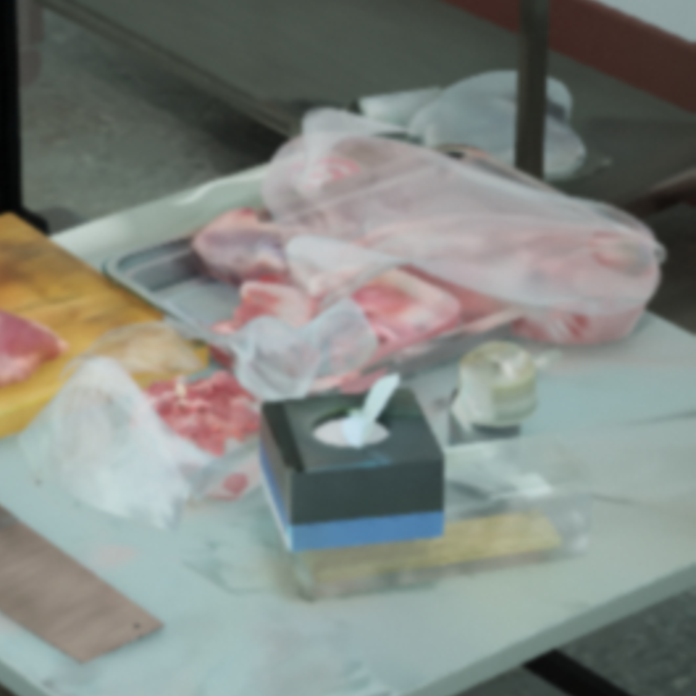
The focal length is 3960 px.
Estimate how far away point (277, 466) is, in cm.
307.0
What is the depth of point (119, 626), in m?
3.082
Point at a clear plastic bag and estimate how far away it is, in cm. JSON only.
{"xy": [487, 253], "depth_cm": 340.6}
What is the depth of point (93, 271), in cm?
359.0
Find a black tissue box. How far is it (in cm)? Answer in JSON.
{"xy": [361, 489], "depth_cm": 303.8}
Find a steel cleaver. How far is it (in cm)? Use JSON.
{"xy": [6, 576], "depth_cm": 315.2}
